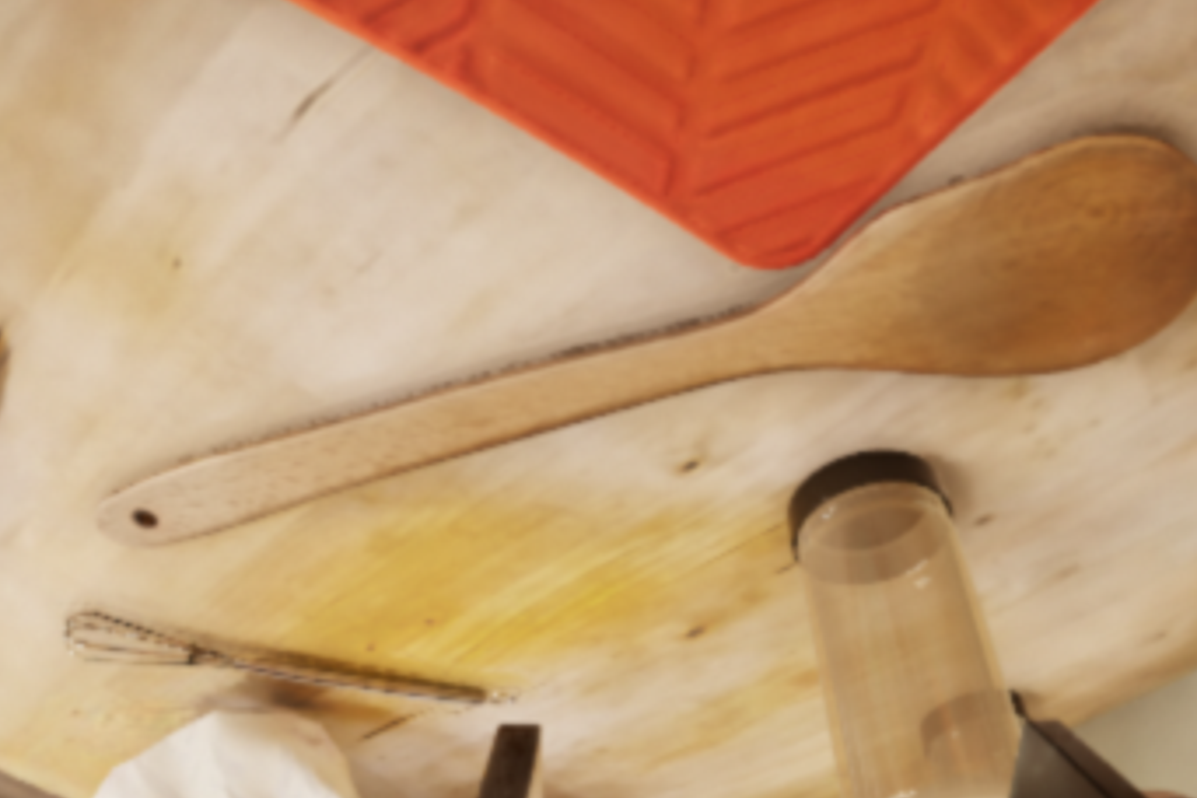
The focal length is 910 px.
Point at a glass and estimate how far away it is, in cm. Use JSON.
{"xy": [869, 561], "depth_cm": 23.0}
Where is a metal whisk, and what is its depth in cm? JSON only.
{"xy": [323, 677], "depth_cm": 31.5}
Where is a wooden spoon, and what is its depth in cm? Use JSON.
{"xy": [1142, 208], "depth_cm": 18.5}
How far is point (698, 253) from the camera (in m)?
0.20
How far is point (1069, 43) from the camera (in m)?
0.16
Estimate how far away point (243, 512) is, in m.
0.25
